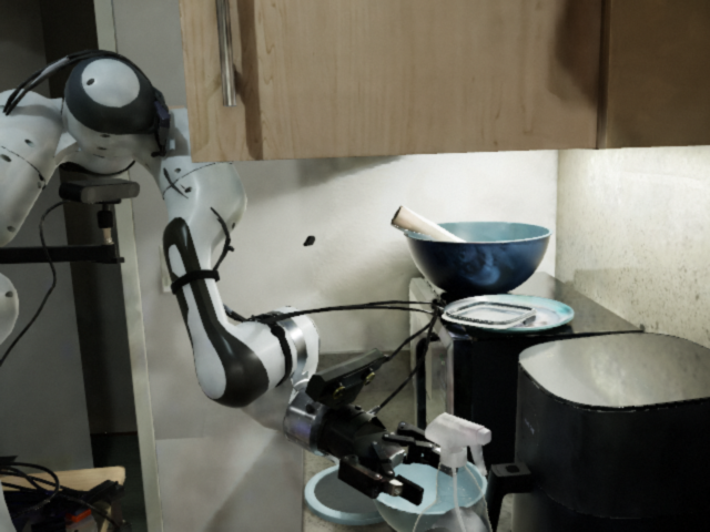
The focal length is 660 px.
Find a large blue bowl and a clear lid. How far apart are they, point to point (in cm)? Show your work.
Large blue bowl: at (513, 254), depth ≈ 121.1 cm
Clear lid: at (473, 313), depth ≈ 116.1 cm
Offset in the image plane ≈ 13.4 cm
Depth offset = 121.1 - 116.1 = 5.0 cm
Distance = sqrt(offset in the image plane^2 + depth offset^2) = sqrt(13.4^2 + 5.0^2) = 14.3 cm
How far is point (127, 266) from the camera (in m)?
1.487
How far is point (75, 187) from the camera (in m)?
1.085
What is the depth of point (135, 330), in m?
1.517
